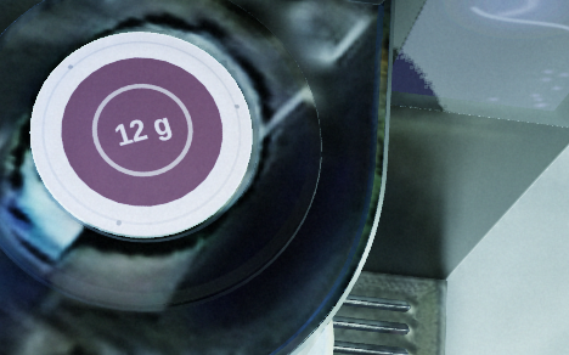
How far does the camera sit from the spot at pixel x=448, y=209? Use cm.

Roughly 50.5 centimeters.

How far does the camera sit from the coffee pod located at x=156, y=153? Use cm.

Roughly 30.9 centimeters.

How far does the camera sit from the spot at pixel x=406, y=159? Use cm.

Roughly 46.2 centimeters.

